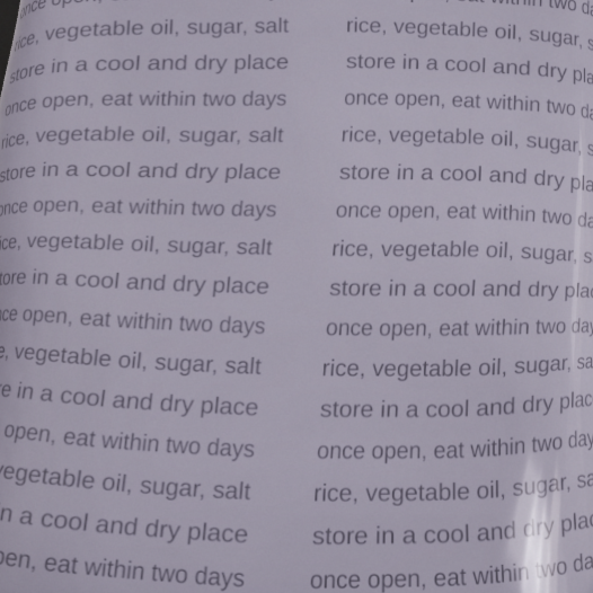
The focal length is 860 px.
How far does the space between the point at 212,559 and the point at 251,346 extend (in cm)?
2.4

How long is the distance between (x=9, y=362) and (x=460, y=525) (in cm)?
5.4

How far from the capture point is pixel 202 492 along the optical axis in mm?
96

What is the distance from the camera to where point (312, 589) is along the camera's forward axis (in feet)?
0.310

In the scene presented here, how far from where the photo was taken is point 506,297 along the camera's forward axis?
10.1 centimetres

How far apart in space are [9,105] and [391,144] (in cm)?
4.8

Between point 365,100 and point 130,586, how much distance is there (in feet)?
0.205

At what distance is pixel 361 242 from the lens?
4.01 inches

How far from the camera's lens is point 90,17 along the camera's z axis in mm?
106

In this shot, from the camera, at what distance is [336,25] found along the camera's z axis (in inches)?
4.20

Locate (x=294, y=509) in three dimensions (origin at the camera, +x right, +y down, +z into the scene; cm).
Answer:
(0.0, 2.4, 9.6)

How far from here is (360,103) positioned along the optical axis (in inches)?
4.13

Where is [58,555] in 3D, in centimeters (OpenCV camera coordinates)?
(-2.6, 2.8, 9.4)

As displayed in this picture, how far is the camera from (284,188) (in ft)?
0.337

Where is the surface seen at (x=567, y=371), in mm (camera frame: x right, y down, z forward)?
(31, 9, 100)

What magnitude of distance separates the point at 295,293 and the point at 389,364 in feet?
0.044

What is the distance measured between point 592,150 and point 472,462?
41 mm

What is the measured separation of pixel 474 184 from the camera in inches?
4.08
